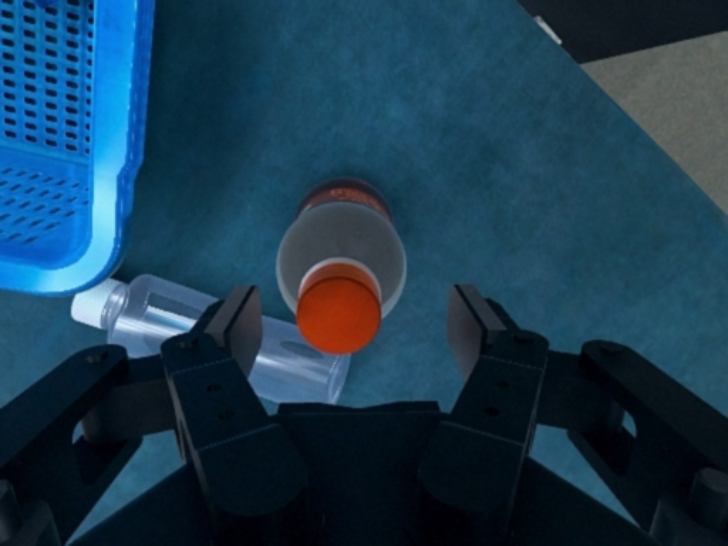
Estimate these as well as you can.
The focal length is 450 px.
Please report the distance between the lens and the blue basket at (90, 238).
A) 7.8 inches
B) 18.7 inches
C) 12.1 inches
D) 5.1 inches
A
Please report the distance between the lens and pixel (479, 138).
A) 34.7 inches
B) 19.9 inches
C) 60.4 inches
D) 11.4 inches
D
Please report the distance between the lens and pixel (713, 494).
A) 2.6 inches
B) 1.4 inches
A
